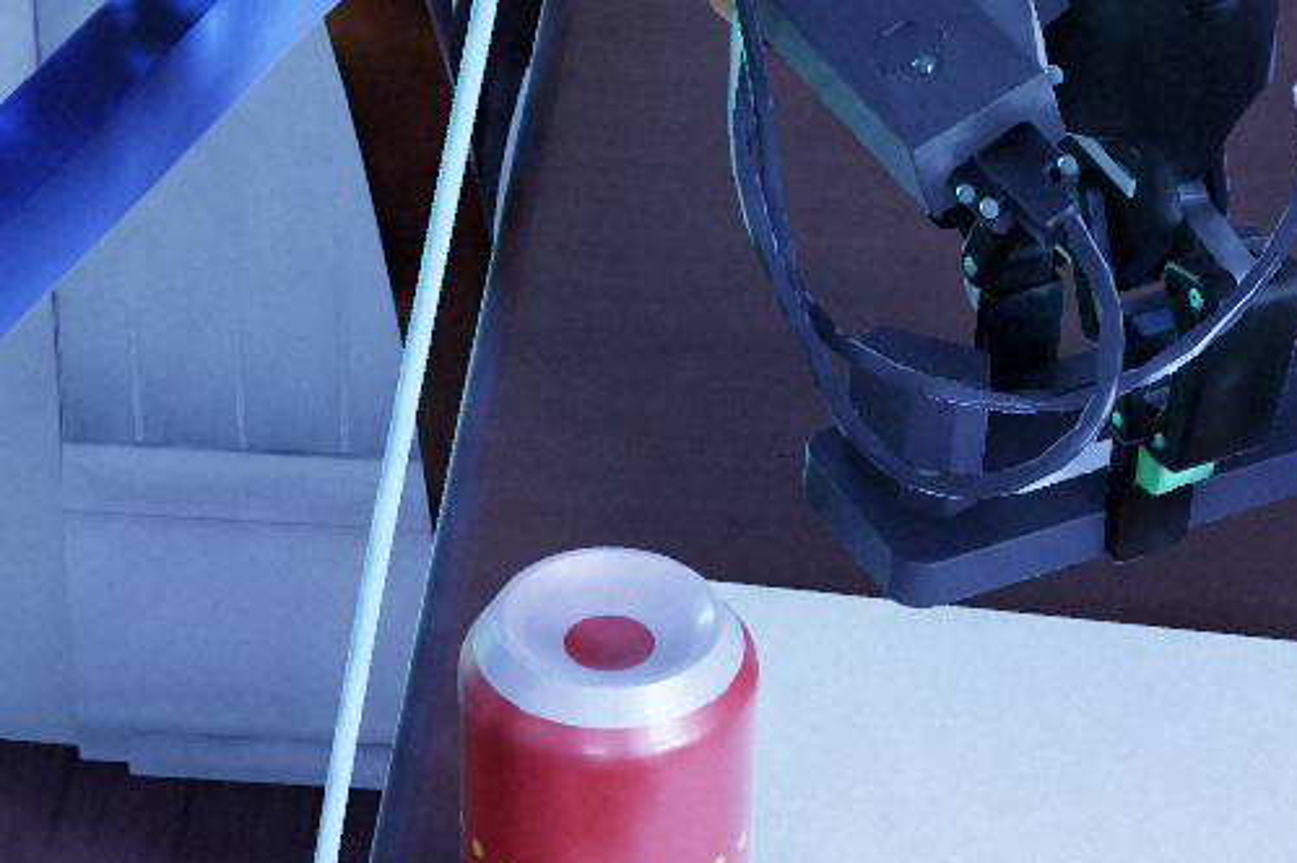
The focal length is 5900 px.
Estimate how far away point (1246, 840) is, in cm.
142.5
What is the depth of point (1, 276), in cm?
99.4
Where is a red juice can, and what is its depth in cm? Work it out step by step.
Pixel: (622, 809)
Endpoints: (460, 742), (756, 742)
Size in the image = 756 − 460 = 296 px
Physical size ≈ 6.5 cm
Distance = focal length × physical size ÷ size in the image = 5900 × 6.5 ÷ 296 = 129.6 cm
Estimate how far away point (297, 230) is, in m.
2.478
